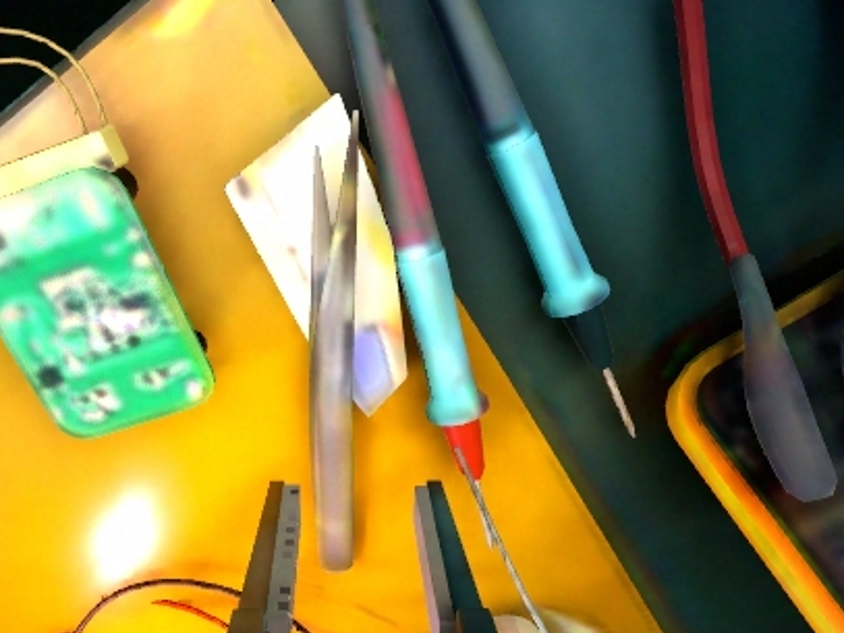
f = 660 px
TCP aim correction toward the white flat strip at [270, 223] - Left by 2.1 cm / up by 6.5 cm.
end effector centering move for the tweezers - Left by 0.5 cm / up by 4.4 cm.
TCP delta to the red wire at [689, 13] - Right by 7.1 cm / up by 11.1 cm / forward by 2.0 cm.
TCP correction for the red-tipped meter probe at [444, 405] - Right by 2.3 cm / up by 2.1 cm.
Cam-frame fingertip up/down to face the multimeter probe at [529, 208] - Up.
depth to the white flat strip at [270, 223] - 16.3 cm.
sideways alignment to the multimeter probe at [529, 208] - Right by 4.1 cm.
